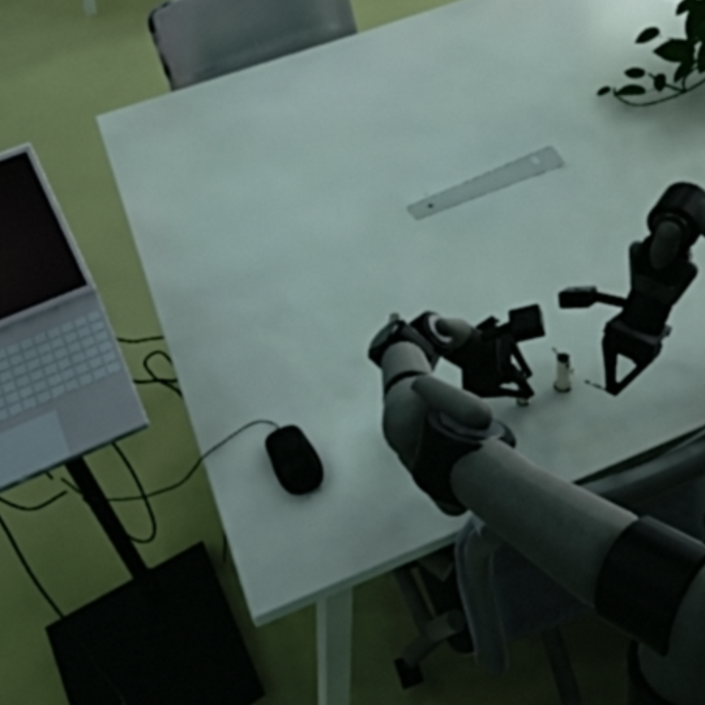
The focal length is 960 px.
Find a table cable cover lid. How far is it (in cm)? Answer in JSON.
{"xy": [513, 170], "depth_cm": 170.2}
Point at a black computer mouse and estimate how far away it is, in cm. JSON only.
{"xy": [289, 446], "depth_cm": 130.0}
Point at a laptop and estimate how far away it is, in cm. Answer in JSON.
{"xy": [2, 284], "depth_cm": 126.8}
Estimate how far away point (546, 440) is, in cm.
129.8
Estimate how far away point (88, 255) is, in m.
2.81
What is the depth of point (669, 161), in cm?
167.1
